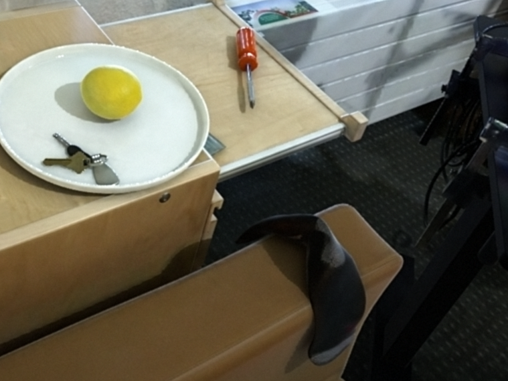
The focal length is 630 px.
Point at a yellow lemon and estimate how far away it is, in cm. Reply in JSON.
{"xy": [116, 93], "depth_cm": 74.5}
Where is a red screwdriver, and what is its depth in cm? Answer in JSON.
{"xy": [242, 38], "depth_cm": 100.6}
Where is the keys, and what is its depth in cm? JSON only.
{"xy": [110, 178], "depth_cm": 70.2}
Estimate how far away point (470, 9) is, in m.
1.709
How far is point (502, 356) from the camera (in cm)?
148.2
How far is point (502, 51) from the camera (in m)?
1.025
